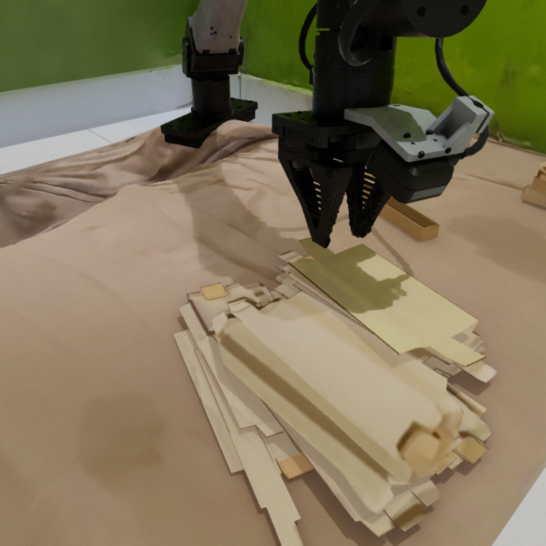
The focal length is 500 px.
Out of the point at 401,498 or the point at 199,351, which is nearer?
the point at 401,498

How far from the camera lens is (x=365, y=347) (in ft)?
1.14

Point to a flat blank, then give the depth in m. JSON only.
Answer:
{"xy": [197, 376], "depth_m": 0.353}

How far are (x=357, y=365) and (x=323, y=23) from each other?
0.23 meters

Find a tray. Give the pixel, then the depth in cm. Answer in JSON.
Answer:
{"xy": [527, 191], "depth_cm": 59.7}

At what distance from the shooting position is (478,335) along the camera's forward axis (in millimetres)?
383

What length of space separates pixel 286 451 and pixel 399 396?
7.8 cm

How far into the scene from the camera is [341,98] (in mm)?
344

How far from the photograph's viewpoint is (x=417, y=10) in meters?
0.26

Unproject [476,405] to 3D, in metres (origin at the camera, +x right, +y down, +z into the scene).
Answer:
(0.133, 0.087, 0.328)

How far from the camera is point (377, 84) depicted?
341mm

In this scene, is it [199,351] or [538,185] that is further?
[538,185]

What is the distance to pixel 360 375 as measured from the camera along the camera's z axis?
13.01 inches

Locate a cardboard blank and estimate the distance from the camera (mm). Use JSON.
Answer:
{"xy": [396, 298], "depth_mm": 387}

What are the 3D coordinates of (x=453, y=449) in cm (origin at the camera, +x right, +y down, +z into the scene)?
(10.6, 10.4, 29.6)

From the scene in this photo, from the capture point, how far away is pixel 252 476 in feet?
0.94

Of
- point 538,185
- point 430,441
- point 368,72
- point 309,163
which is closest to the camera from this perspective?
point 430,441

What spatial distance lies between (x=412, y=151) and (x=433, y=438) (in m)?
0.17

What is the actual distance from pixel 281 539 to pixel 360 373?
0.380 ft

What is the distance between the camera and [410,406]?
1.009 feet
